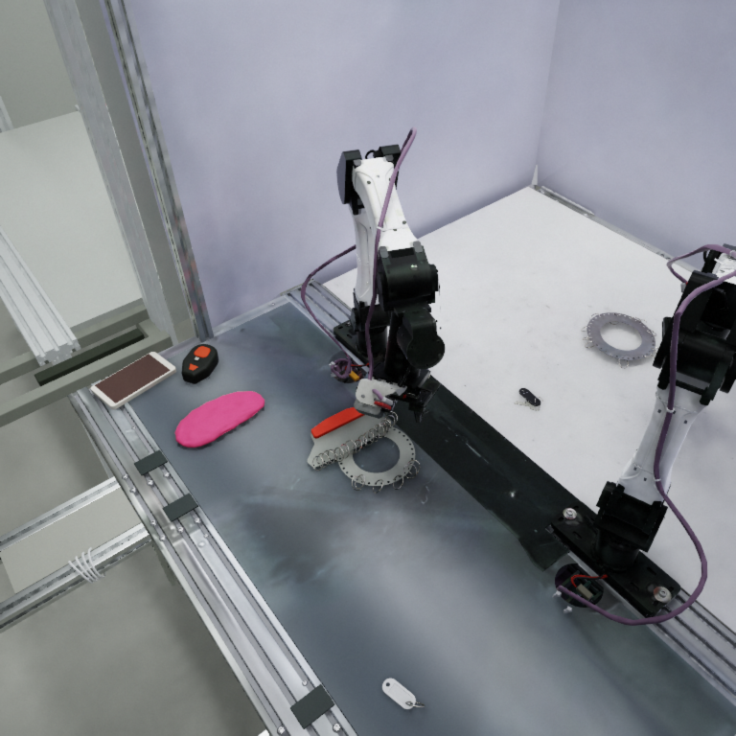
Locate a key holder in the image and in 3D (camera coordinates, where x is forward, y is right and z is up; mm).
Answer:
(329, 446), at (1213, -70, -142)

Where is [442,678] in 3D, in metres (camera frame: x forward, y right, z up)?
(0.923, 0.102, -0.429)

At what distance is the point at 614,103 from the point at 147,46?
1.067 m

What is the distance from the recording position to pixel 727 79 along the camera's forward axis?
1347 millimetres

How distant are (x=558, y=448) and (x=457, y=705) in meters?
0.489

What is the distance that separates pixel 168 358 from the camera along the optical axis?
140.1cm

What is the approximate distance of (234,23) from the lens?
1.143 metres

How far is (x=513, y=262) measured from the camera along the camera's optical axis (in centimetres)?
161.7

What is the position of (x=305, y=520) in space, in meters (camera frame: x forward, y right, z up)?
(1.110, -0.104, -0.253)

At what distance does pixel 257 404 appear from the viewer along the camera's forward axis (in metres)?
1.280

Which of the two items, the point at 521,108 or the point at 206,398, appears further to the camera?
the point at 521,108

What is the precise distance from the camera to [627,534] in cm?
97.4

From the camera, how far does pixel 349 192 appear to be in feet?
3.650

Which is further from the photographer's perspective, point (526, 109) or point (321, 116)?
point (526, 109)

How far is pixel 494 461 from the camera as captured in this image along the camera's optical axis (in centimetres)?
118.6

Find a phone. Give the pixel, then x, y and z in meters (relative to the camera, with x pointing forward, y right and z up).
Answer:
[120, 395], at (1.312, -0.486, -0.054)

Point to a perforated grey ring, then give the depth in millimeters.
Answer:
(642, 352), 1360 millimeters

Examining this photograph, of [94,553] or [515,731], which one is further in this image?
[94,553]

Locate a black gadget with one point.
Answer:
[195, 363]

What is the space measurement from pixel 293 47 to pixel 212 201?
12.72 inches

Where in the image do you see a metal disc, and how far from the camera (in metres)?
(348,466), 1.183 metres

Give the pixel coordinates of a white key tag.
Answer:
[398,694]

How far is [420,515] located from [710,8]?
1134 mm
